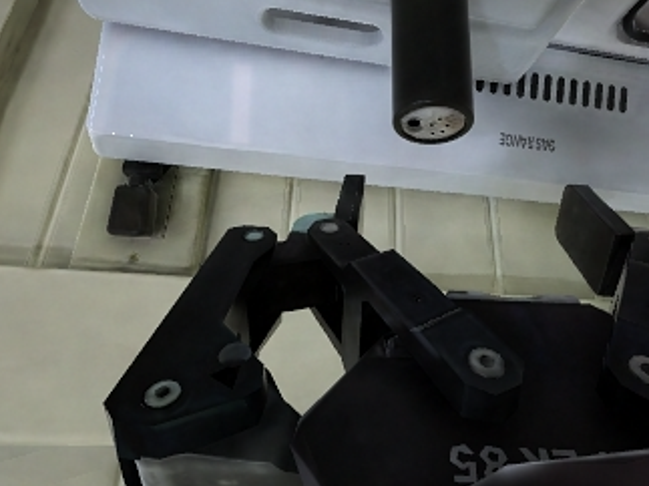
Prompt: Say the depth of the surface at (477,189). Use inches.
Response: roughly 13.1 inches

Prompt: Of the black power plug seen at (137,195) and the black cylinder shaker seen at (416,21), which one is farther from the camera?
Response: the black power plug

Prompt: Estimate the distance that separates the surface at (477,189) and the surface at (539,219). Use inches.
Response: roughly 2.9 inches

